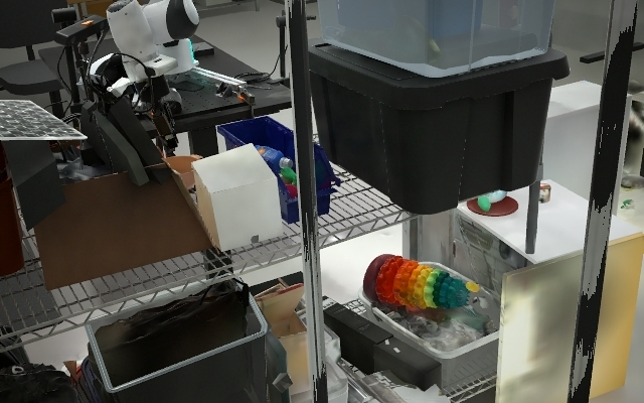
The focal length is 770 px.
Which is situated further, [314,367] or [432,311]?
[432,311]

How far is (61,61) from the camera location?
287.1 cm

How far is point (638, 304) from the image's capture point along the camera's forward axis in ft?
8.586

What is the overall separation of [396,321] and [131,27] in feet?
3.451

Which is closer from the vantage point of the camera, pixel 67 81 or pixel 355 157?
pixel 355 157

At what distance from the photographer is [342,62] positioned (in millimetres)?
1703

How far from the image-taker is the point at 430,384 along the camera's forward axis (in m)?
1.946

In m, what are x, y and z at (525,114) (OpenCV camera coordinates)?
(0.438, -0.187, 1.659)

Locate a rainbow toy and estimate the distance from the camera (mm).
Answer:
[396,283], 2142 mm

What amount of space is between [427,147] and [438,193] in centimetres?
11.5

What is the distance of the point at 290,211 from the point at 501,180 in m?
0.485

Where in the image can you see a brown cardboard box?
(126, 213)

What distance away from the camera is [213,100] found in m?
2.317

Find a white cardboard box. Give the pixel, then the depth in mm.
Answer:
[236, 202], 1539 mm

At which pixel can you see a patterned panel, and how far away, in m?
(39, 123), 1.451 m

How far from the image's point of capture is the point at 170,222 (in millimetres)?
1514

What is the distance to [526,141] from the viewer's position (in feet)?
5.554

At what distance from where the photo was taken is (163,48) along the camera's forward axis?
93.07 inches

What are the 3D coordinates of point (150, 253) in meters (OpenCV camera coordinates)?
(-0.339, 0.102, 1.525)

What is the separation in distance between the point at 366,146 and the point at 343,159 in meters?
0.145

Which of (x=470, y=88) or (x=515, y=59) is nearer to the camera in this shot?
(x=470, y=88)
